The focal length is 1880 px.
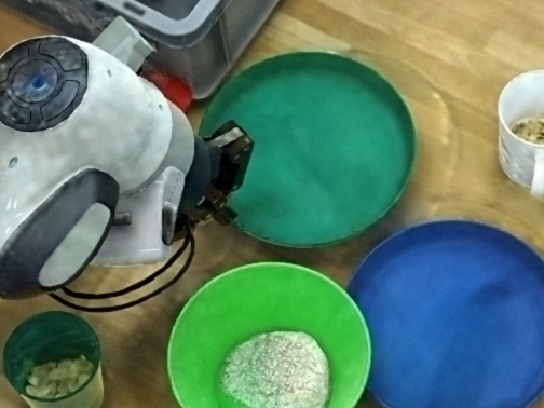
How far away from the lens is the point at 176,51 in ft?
5.201

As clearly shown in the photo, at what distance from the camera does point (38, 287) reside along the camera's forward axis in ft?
4.154

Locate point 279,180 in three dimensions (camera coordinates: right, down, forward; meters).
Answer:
(0.006, -0.019, 1.572)

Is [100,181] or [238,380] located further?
[238,380]

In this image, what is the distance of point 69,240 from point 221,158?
0.865 feet

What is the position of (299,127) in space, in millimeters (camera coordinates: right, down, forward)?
(23, -65, 1594)

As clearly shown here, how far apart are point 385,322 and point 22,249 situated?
39.1 cm

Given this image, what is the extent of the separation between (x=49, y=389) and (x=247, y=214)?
0.725 ft

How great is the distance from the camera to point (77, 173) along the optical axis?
1.250 meters

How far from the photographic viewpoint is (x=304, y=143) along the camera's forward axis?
158.7 cm

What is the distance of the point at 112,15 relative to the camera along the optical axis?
1.568 m

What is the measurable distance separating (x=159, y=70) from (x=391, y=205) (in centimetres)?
23.8

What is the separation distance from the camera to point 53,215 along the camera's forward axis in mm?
1244

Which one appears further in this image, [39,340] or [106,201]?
[39,340]

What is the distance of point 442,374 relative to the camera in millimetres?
1504

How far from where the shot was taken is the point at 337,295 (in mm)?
1479

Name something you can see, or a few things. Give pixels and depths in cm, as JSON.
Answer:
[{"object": "dark green cup", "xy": [50, 331], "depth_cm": 148.5}, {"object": "white mug", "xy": [519, 157], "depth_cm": 153.6}, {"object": "blue plate", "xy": [433, 335], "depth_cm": 152.0}, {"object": "green bowl", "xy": [280, 284], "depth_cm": 150.0}]
